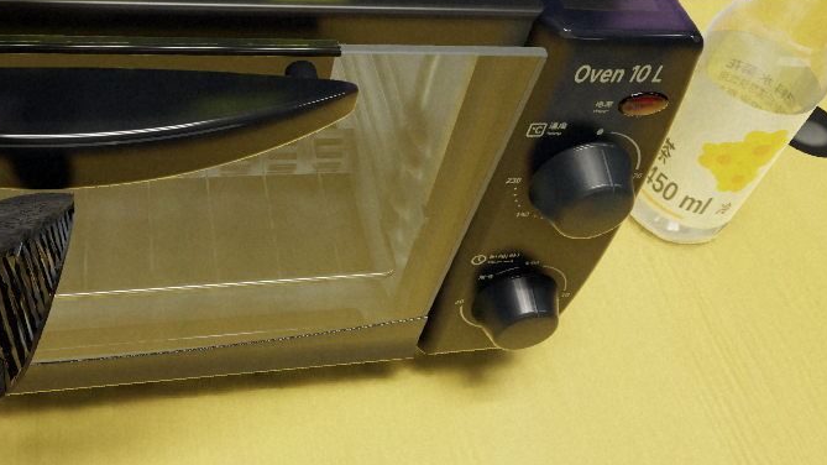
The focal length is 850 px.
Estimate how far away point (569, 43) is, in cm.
24.6
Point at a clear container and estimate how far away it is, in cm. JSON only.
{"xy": [747, 111], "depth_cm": 40.5}
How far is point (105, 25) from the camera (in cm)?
21.9
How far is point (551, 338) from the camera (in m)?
0.423
